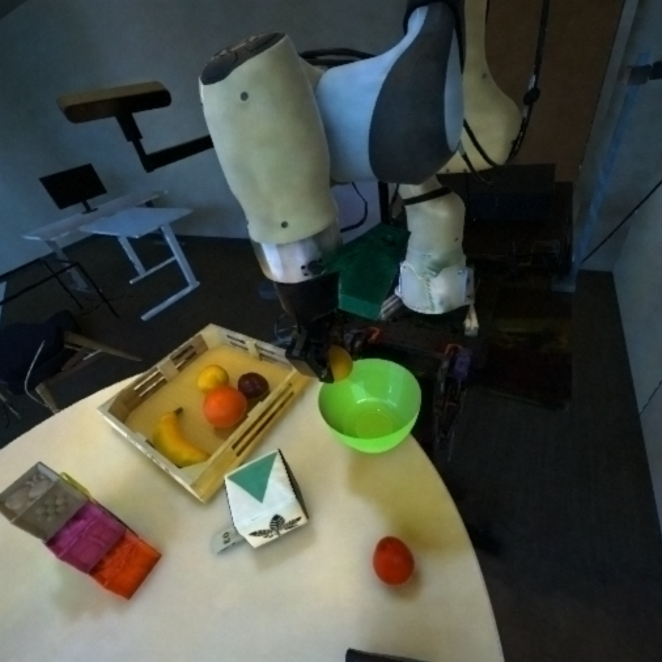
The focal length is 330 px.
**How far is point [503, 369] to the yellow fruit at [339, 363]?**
380 mm.

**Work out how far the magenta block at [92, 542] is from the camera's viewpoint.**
389 mm.

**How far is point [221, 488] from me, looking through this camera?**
501 mm.

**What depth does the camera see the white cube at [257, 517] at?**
381 mm.

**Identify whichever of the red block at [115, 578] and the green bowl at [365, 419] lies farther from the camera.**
The green bowl.

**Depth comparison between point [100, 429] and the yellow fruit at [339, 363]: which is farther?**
Point [100, 429].

